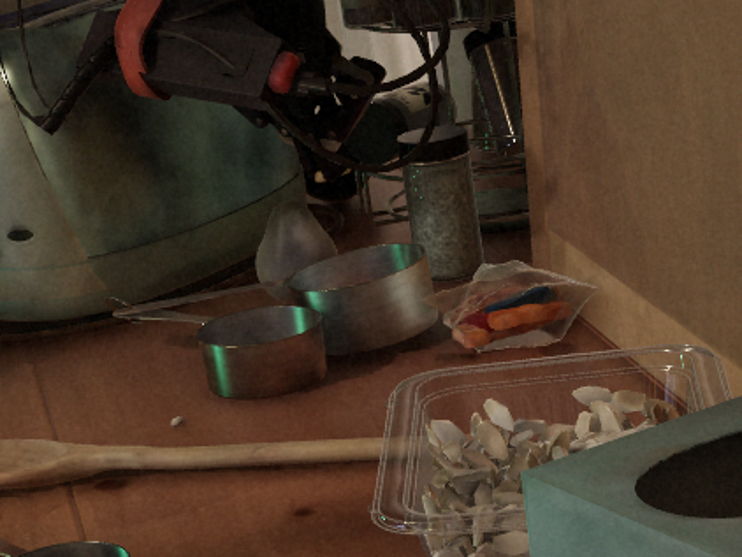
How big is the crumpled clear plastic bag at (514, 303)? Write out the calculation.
Actual size ≈ 8.3 cm
Endpoints: (439, 311), (588, 297)
Apparent size = √((588 - 439)² + (311 - 297)²) = 150 px
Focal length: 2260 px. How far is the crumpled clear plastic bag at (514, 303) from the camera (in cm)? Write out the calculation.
Distance from the camera = focal length · actual size / apparent size = 2260 · 8.3 / 150 = 125.1 cm
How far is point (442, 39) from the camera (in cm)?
126.4
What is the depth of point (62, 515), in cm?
112.0
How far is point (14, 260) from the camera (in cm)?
142.9
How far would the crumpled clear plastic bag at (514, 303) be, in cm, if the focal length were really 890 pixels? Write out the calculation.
Distance from the camera = focal length · actual size / apparent size = 890 · 8.3 / 150 = 49.2 cm
